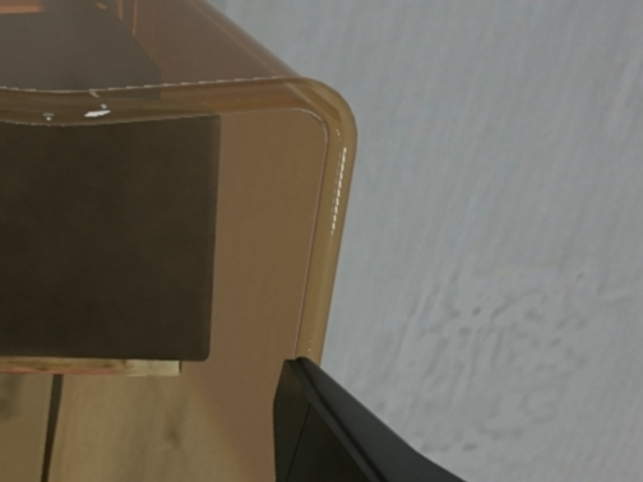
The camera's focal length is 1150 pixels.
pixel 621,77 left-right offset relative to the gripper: 11 cm to the right
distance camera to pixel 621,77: 25 cm
